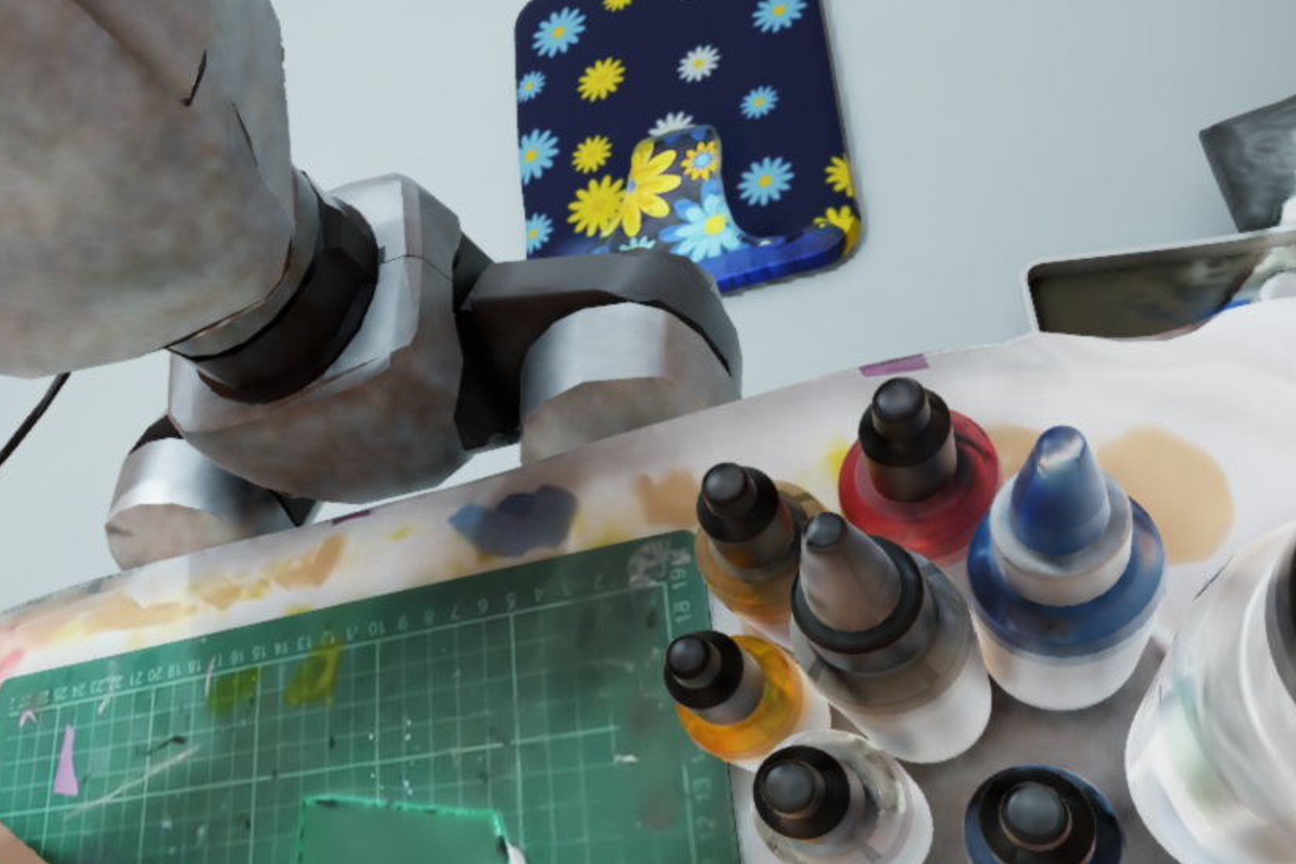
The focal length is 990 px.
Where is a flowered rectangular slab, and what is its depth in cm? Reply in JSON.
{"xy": [619, 72], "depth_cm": 130.3}
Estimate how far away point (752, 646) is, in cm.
22.7
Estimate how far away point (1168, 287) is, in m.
0.875
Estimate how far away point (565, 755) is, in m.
0.288
